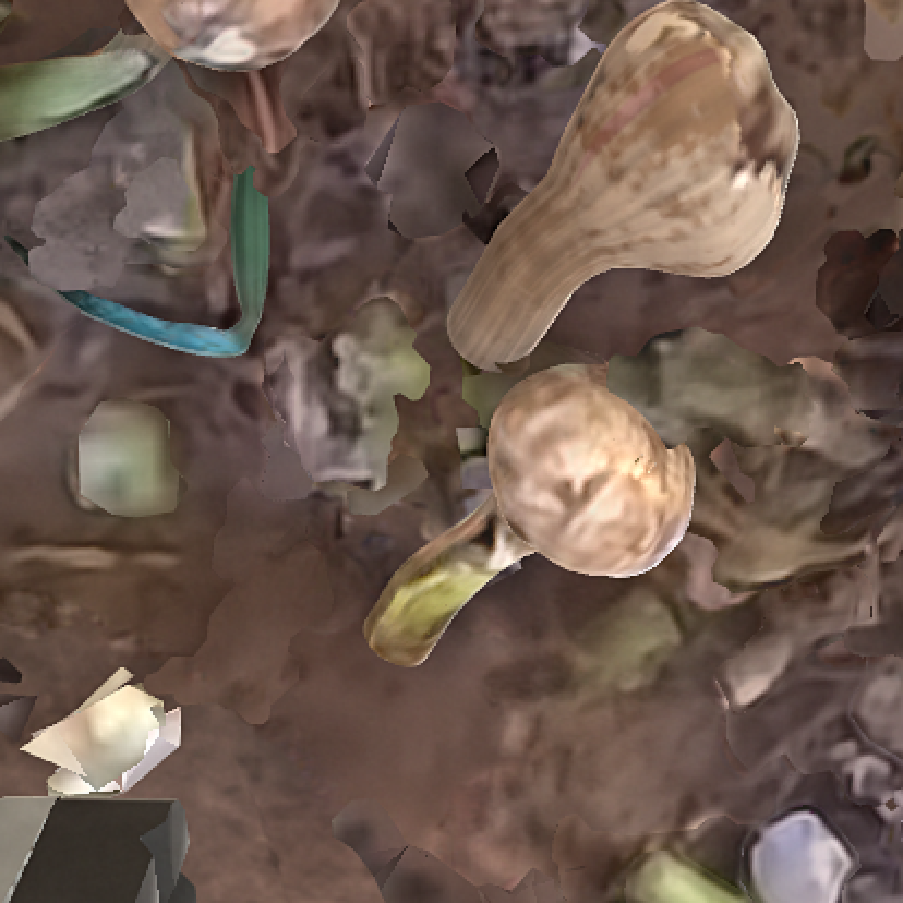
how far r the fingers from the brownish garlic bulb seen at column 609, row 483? 259mm
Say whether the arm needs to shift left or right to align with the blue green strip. left
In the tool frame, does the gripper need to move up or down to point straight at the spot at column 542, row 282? down
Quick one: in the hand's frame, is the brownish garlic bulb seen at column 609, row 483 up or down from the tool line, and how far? down: 75mm
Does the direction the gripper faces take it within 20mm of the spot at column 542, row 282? no
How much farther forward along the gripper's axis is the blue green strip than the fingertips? 294mm
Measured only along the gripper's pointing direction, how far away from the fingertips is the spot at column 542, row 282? 252mm
